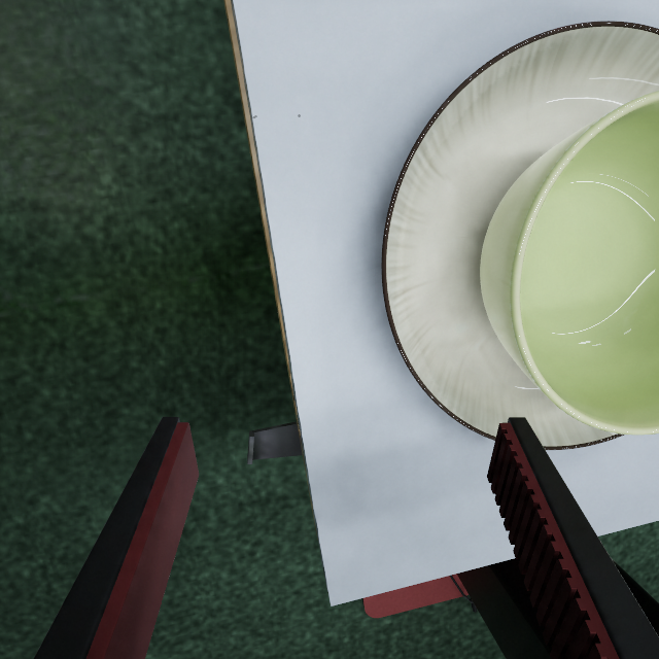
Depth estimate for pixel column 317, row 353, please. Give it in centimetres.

23.6 cm from the camera.

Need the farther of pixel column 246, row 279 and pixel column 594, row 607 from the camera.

Pixel column 246, row 279 is deeper.

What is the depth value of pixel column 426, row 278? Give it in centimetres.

Estimated at 22.5 cm.

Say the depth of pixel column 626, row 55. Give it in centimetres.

Depth: 20.4 cm.

